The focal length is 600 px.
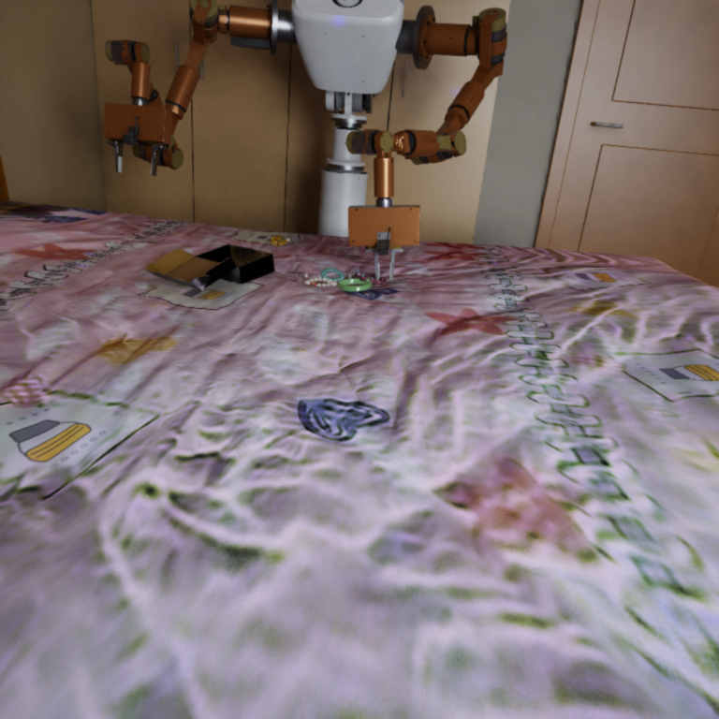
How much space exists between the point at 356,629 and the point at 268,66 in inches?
92.54

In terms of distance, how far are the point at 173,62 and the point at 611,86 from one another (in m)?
1.87

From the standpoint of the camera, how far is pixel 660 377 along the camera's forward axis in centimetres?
91.5

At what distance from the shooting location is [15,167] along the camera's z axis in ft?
6.77

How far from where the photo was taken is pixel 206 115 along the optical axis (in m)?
2.44

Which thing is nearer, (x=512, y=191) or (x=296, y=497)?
(x=296, y=497)

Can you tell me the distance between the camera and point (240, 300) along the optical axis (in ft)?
3.88

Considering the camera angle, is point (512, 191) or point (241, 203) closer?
point (241, 203)

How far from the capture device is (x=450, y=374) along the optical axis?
2.924ft

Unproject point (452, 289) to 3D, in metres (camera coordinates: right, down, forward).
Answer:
(0.204, -0.153, 1.319)

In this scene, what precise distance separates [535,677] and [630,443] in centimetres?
38.2

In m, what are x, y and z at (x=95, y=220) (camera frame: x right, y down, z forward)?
(-0.765, -0.404, 1.746)

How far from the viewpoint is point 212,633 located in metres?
0.44

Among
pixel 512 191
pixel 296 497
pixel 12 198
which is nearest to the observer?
pixel 296 497

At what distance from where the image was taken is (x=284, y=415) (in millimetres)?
745

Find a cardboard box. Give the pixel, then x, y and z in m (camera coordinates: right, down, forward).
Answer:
(168, 267), at (-0.420, -0.203, 1.325)

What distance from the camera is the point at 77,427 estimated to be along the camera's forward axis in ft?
2.33

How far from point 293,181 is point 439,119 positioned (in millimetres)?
635
